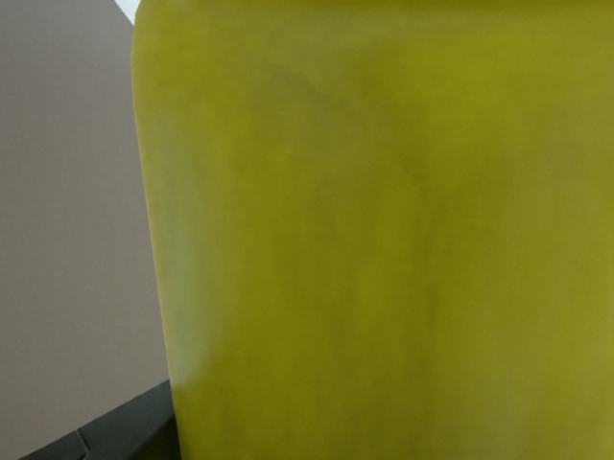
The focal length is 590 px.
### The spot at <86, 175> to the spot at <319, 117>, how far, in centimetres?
41 cm

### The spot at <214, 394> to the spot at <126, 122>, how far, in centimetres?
48 cm

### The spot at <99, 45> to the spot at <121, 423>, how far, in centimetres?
57 cm

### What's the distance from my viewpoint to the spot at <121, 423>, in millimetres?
76 mm

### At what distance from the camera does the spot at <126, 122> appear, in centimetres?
51 cm

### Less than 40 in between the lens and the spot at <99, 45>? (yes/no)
Yes

